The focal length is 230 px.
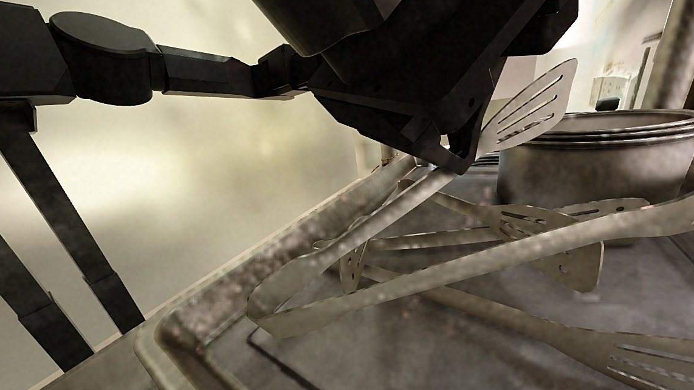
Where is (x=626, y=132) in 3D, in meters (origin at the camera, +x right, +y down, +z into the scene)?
(0.262, -0.058, 0.229)

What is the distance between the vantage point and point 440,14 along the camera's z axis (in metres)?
0.08

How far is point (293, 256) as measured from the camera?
0.868 ft

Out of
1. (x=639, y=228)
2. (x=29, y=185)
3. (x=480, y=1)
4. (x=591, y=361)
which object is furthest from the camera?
(x=29, y=185)

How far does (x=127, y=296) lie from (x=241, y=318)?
1.764 ft

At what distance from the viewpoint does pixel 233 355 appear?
171mm

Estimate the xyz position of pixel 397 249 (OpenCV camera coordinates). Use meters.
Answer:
(0.056, 0.064, 0.266)

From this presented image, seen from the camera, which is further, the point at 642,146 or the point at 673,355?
the point at 642,146

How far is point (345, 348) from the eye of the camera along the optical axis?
163 millimetres

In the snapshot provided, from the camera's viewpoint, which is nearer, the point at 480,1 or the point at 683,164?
the point at 480,1

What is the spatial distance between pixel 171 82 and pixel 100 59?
108 millimetres

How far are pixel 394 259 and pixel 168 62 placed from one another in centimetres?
56.6

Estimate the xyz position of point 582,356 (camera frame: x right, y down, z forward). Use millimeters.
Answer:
(126, 88, 126)

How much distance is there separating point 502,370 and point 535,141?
0.24 metres

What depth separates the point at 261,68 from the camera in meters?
0.65

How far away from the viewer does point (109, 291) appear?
0.50m

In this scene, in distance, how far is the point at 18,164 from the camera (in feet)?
1.30

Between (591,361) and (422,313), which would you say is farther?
(422,313)

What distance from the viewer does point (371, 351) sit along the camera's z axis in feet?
0.52

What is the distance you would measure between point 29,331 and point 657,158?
3.071 feet

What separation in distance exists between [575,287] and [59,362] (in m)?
0.82

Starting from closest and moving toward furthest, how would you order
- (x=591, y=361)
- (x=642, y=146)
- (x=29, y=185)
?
(x=591, y=361), (x=642, y=146), (x=29, y=185)

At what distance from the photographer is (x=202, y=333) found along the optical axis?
0.18 metres
